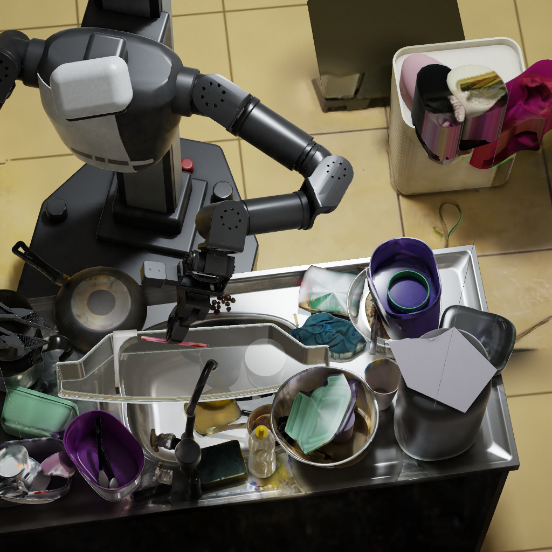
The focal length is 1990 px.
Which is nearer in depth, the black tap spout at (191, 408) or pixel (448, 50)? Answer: The black tap spout at (191, 408)
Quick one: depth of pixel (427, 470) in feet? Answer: 14.2 feet
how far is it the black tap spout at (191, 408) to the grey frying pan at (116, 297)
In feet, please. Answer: 1.4 feet
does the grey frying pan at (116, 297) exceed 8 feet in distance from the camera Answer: Yes
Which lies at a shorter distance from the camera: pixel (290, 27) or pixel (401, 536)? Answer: Pixel (401, 536)
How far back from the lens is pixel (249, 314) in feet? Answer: 14.8 feet
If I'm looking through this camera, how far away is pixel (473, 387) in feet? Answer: 13.5 feet
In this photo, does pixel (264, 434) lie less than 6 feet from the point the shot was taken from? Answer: No
